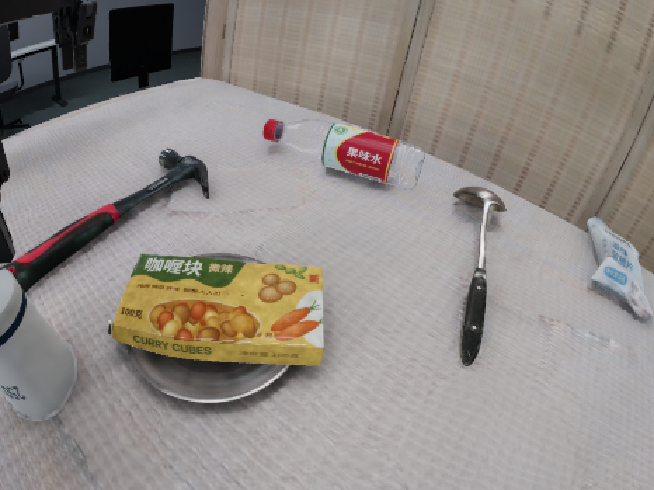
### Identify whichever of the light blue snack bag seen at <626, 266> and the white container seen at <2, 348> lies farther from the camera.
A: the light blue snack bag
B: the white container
A

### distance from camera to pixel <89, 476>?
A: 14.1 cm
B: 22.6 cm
A

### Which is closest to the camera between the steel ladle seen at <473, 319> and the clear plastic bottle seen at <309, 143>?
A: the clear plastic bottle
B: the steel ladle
B

